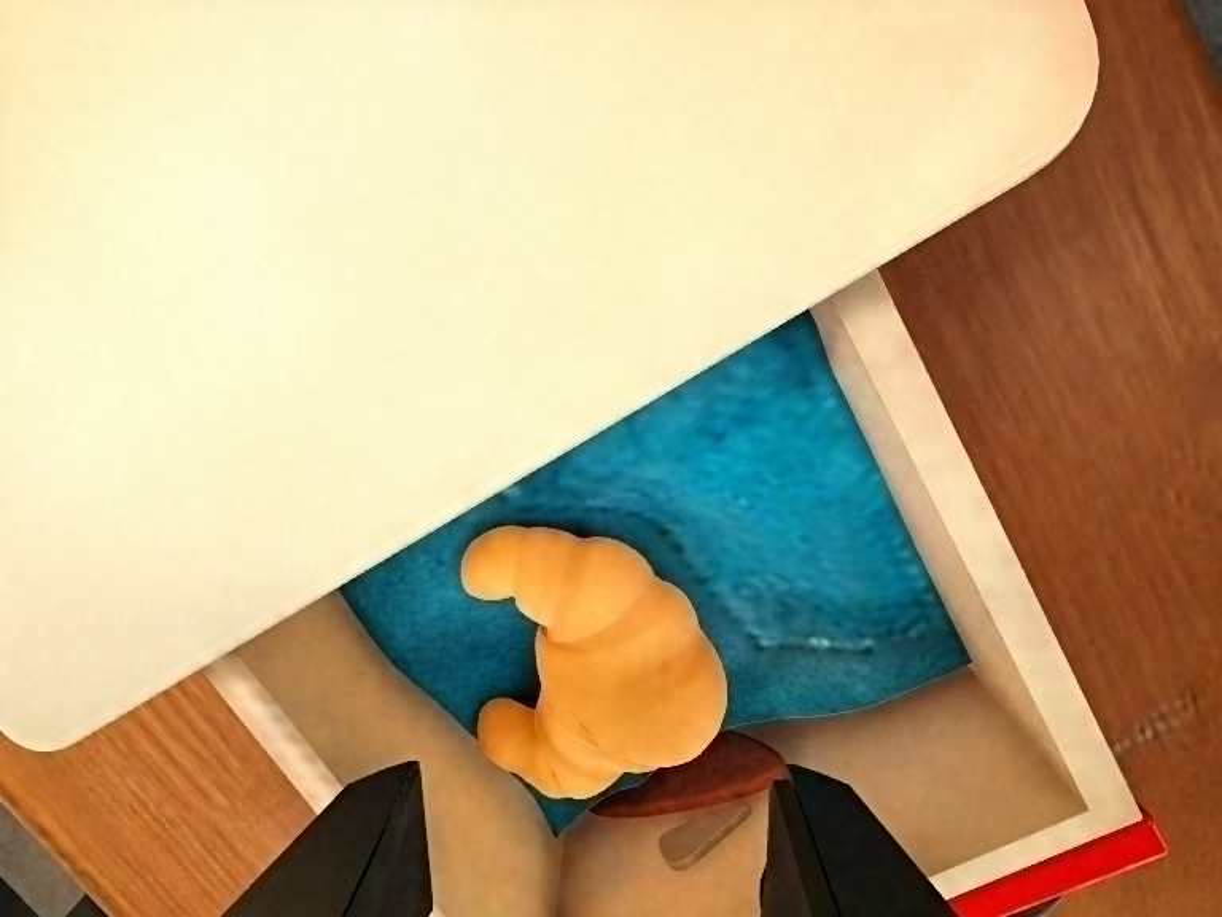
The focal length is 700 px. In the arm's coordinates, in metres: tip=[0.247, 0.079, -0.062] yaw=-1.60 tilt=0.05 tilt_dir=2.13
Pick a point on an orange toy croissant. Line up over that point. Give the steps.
Orange toy croissant: at (603, 706)
Going straight down, the gripper lands at: (603, 704)
Error right in the picture ≈ 0.000 m
Error up in the picture ≈ -0.001 m
Picture right, in the arm's axes = (cos(yaw), sin(yaw)) = (cos(-1.60), sin(-1.60)) = (-0.029, -1.000)
Picture up, in the arm's axes = (-sin(yaw), cos(yaw)) = (1.000, -0.029)
Move = error right · picture right + error up · picture up = 0.000 · (-0.029, -1.000) + (-0.001) · (1.000, -0.029) = (-0.001, 0.000) m
Goal = tip + move = (0.247, 0.079) + (-0.001, 0.000) = (0.246, 0.079) m
Distance to move = √((-0.001)² + 0.000²) = 0.001 m
Lined up already (within 0.02 m)? 0.001 < 0.02, so yes
